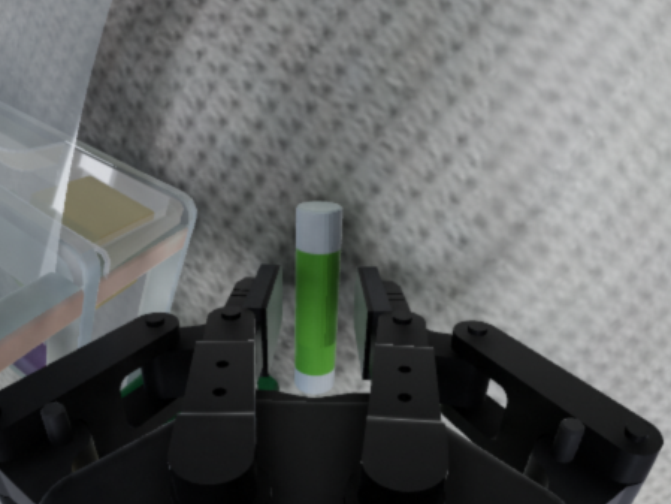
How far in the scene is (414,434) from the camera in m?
0.064

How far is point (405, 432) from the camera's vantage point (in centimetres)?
6.4

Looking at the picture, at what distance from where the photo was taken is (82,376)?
8.3cm

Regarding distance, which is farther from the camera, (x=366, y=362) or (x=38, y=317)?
(x=366, y=362)

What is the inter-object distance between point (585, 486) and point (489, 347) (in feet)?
0.133

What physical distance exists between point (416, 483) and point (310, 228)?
10.4 centimetres

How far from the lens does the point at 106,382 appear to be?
0.286 feet

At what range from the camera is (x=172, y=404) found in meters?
0.109

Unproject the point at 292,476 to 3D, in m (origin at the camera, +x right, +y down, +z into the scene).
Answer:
(-0.006, 0.034, 0.066)

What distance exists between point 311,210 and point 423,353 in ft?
0.238

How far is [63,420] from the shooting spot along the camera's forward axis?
0.236 feet

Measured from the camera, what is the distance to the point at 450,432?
0.077 meters

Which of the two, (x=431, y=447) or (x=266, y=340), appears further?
(x=266, y=340)

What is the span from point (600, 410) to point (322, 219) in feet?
0.327

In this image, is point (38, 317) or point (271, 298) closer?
point (38, 317)

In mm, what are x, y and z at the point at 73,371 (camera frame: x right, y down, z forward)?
(-54, 26, 84)

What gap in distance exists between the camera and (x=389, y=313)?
0.390 feet

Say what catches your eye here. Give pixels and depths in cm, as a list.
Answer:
- green cylinder (314, 289): 15.7 cm
